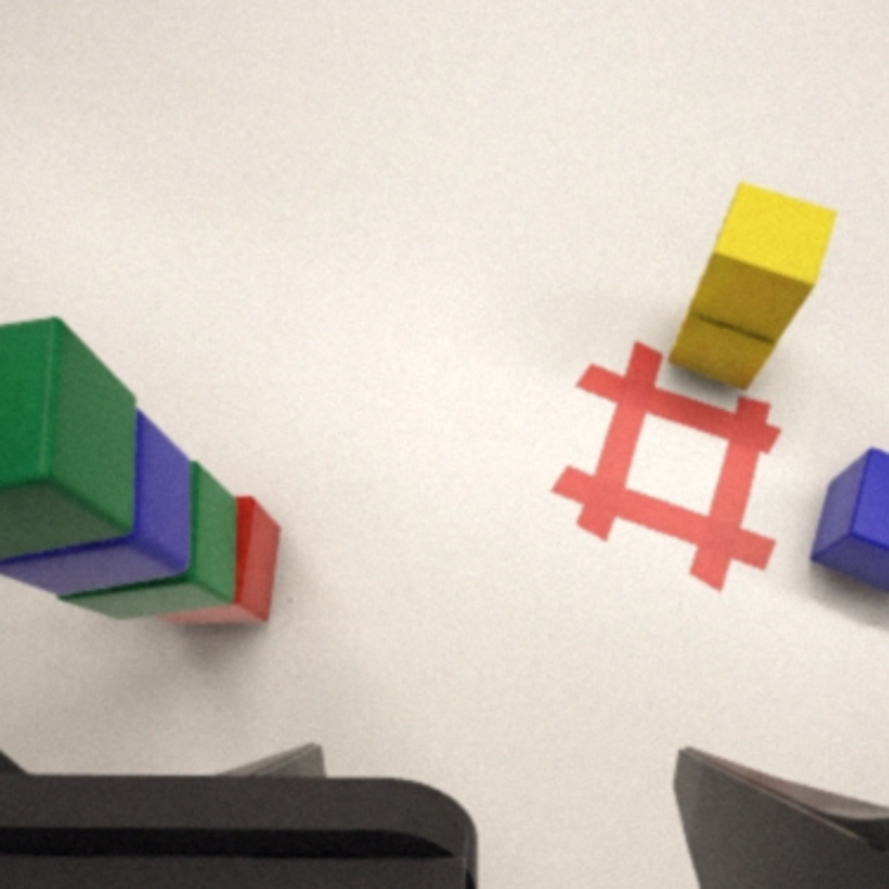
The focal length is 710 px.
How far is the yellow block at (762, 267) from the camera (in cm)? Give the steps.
Actual size ≈ 6.7 cm
Edges: (741, 328), (787, 196)
Apparent size = √((787 - 741)² + (328 - 196)²) = 140 px
Depth = focal length · actual size / apparent size = 710 · 6.7 / 140 = 34.0 cm
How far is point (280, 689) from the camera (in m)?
0.340
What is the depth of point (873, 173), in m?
0.490
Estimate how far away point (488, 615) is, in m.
0.356
